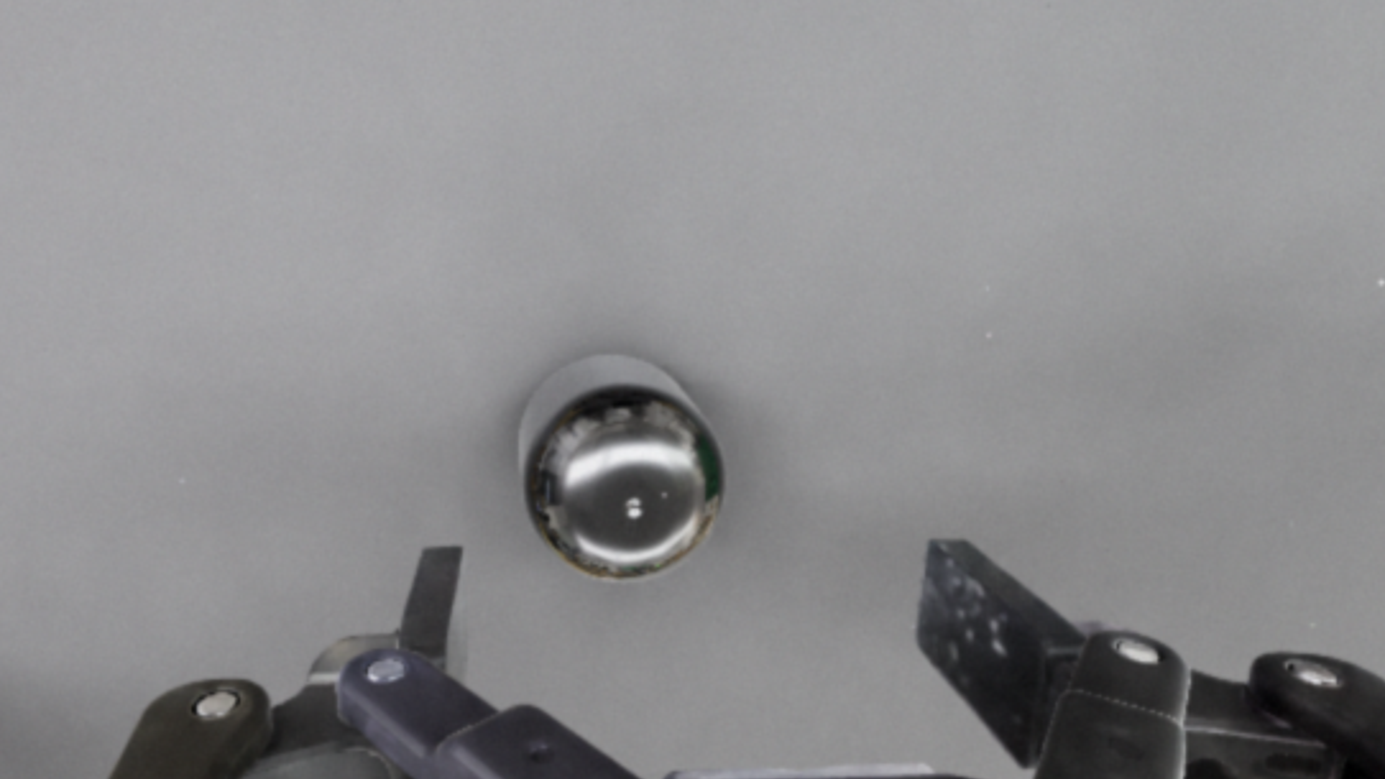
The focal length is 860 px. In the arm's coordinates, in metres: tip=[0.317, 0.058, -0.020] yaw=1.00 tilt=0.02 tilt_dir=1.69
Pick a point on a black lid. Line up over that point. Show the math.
Black lid: pixel (637, 440)
Where the gripper would land: (652, 499)
Offset right in the picture ≈ -0.004 m
Offset up in the picture ≈ 0.014 m
Picture right, in the arm's axes = (cos(yaw), sin(yaw)) = (cos(1.00), sin(1.00)) = (0.540, 0.841)
Picture up, in the arm's axes = (-sin(yaw), cos(yaw)) = (-0.841, 0.540)
Move = offset right × picture right + offset up × picture up = -0.004 × (0.540, 0.841) + 0.014 × (-0.841, 0.540) = (-0.014, 0.004) m
New position = tip + move = (0.317, 0.058) + (-0.014, 0.004) = (0.303, 0.062) m
Length of the move = √((-0.014)² + 0.004²) = 0.015 m
Lined up already (within 0.02 m)? 0.015 < 0.02, so yes
